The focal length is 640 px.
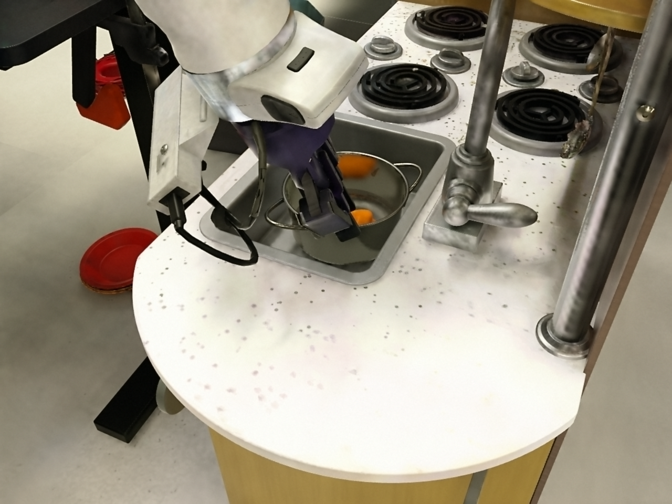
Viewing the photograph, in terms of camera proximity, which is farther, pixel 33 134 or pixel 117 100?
pixel 33 134

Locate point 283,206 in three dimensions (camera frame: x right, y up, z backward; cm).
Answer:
(-5.9, 5.1, -71.7)

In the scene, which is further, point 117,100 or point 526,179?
point 117,100

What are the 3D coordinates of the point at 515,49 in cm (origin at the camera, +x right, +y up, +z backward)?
(24.6, 27.7, -87.3)

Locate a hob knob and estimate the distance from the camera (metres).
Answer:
[523, 67], 0.796 metres

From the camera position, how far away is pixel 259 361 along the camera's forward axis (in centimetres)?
48.4

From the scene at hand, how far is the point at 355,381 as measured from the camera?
0.470 meters

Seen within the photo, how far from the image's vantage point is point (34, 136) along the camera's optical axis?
179.1 cm

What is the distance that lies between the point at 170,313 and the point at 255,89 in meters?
0.206

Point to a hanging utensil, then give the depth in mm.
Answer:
(571, 147), 576 mm

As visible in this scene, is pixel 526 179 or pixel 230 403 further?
pixel 526 179

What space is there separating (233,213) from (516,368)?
30.9cm

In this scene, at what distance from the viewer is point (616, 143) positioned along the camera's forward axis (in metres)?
0.375

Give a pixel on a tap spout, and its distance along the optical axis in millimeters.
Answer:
(502, 10), 492 millimeters

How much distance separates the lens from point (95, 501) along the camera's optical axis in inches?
39.27

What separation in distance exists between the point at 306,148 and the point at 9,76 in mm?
1948

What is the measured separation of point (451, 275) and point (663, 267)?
3.324 feet

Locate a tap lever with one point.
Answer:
(457, 209)

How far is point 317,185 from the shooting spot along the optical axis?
1.684 ft

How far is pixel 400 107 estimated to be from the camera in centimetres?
74.0

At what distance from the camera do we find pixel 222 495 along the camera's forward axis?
1.001m
